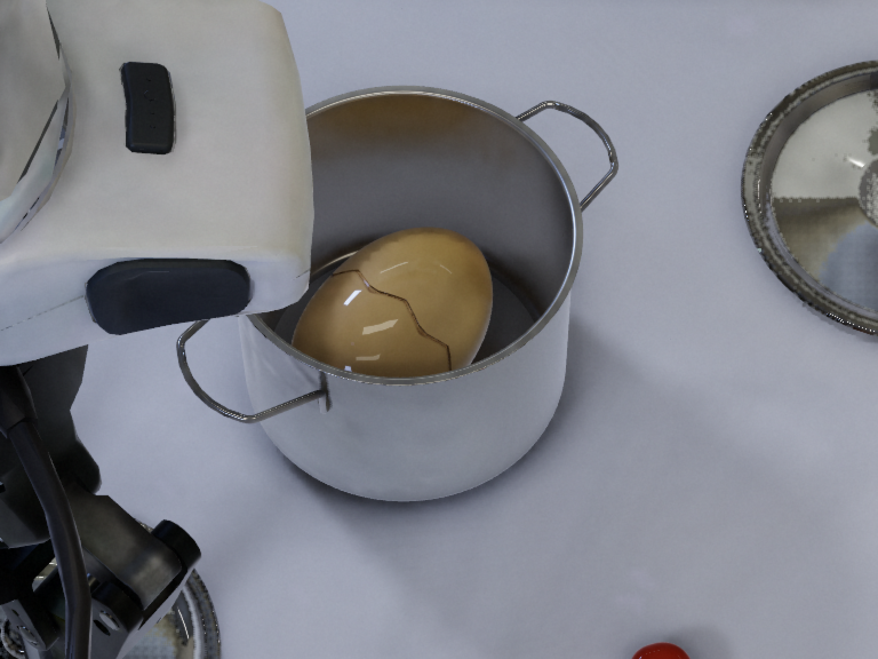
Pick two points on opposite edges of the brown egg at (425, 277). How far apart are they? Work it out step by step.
Real span ≈ 3.8 cm
Opposite edges: (377, 239), (488, 327)
Span in the image = sqrt((488 - 377)^2 + (327 - 239)^2) = 142 px
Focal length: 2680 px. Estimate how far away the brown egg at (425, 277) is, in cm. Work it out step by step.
Depth = focal length * real span / span in the image = 2680 * 3.8 / 142 = 71.7 cm
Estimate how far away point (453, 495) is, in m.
0.731
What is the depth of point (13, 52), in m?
0.473
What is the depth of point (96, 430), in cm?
74.3
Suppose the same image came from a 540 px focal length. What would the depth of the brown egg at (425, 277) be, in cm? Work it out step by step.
Depth = focal length * real span / span in the image = 540 * 3.8 / 142 = 14.5 cm
